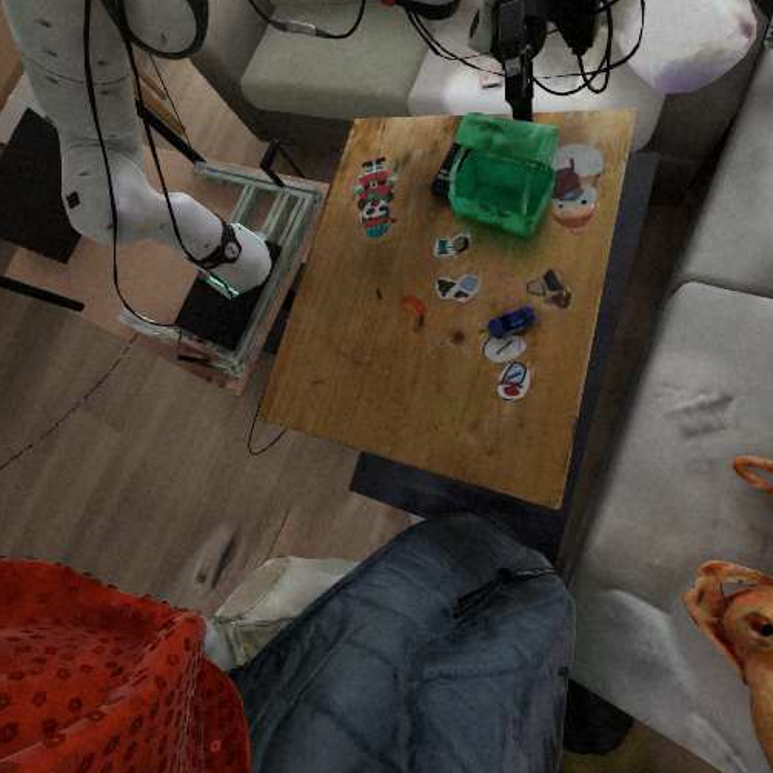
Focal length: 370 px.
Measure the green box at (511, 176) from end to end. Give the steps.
Physical size ≈ 14.3 cm
Edge pixels: (452, 166), (554, 184)
Size in the image = √((554 − 452)² + (184 − 166)²) = 104 px
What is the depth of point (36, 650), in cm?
12.6
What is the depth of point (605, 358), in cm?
97.6
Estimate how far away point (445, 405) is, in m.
0.544
